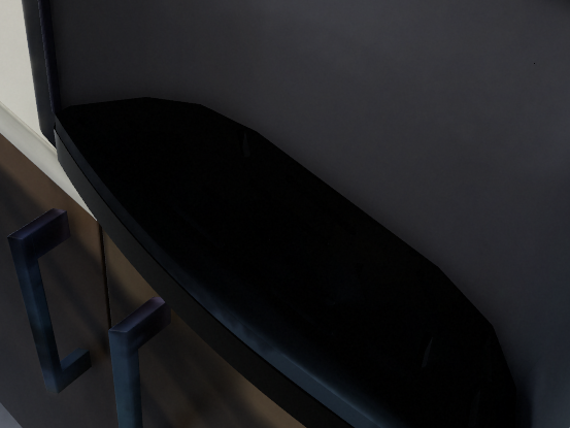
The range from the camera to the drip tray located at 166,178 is 393 mm.
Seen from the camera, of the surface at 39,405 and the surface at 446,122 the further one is the surface at 39,405.
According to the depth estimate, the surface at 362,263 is 371 mm from the camera.
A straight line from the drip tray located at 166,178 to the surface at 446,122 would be 146 mm long.
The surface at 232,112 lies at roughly 428 mm from the camera.
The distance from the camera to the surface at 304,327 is 345 mm.
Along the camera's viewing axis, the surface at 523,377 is 334 mm out.
